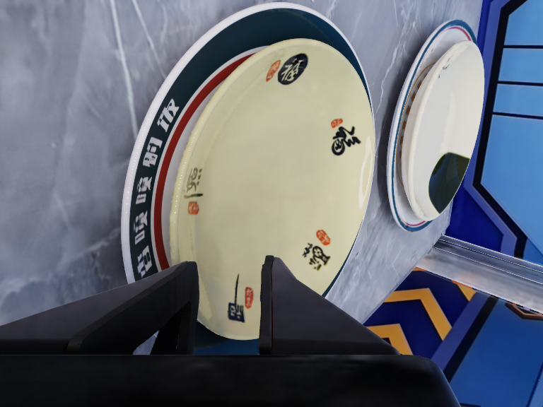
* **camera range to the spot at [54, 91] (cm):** 13.4
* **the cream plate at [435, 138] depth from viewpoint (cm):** 36.6
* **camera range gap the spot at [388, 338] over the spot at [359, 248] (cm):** 12.1
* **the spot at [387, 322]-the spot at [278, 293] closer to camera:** spot at [278, 293]
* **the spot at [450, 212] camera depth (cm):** 53.4
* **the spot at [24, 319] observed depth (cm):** 6.8
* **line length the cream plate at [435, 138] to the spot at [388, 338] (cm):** 23.1
